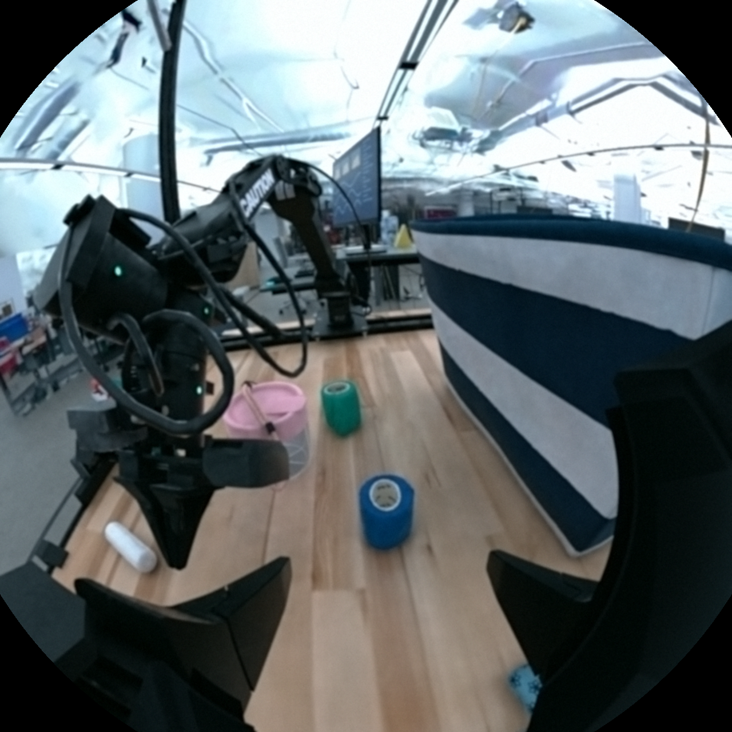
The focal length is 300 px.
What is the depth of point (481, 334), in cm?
23.5
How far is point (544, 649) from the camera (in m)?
0.048
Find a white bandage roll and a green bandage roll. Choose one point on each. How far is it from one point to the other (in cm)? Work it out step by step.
White bandage roll: pixel (132, 548), depth ≈ 18.1 cm
Green bandage roll: pixel (339, 402), depth ≈ 35.8 cm
Offset across the image ≈ 22.8 cm
Depth offset = 35.8 - 18.1 = 17.7 cm
Distance = sqrt(offset across the image^2 + depth offset^2) = sqrt(22.8^2 + 17.7^2) = 28.9 cm
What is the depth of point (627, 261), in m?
0.081
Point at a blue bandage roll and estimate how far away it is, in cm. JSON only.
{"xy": [394, 508], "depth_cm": 20.6}
